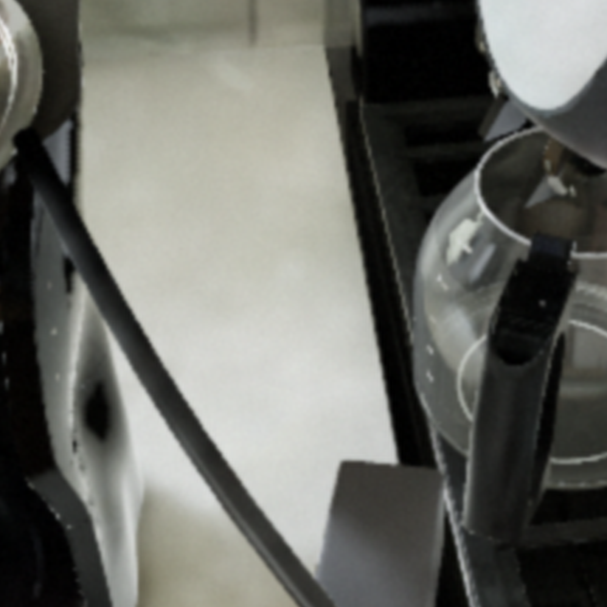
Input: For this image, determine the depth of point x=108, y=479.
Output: approx. 69.0 centimetres
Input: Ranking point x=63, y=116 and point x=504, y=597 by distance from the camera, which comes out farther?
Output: point x=504, y=597
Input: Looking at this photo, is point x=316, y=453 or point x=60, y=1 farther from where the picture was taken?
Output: point x=316, y=453
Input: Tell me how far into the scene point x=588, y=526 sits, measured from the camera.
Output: approx. 70.4 centimetres
